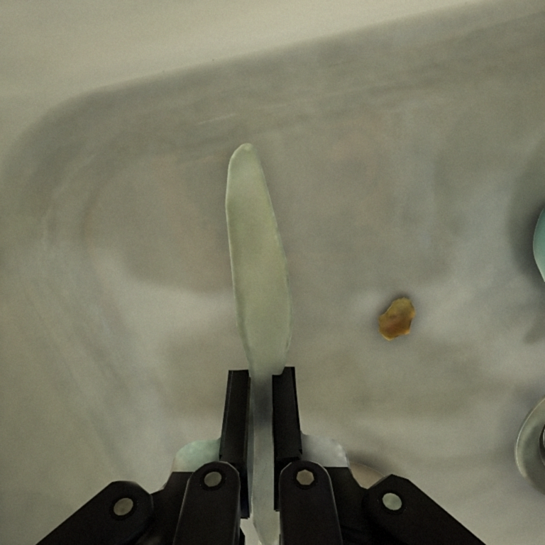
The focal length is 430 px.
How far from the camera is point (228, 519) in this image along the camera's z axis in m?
0.089

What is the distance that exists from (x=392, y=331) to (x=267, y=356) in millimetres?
81

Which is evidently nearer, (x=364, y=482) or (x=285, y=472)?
(x=285, y=472)

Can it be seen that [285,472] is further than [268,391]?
No

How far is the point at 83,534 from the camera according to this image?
0.283 ft

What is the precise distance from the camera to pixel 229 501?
92 millimetres

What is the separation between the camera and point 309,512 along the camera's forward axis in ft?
0.295

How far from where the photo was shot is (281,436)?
0.367ft

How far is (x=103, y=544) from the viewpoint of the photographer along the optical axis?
0.085 metres

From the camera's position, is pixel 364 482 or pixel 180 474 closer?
pixel 180 474

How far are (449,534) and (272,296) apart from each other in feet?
0.219

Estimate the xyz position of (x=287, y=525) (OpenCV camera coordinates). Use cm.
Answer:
(0.3, 5.1, 8.7)

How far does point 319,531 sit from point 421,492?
24mm

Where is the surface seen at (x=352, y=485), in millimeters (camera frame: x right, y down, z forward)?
(19, 50, 102)

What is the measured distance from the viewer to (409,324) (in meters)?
0.191

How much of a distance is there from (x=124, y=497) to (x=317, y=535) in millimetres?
42

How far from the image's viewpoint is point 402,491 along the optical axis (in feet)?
0.309
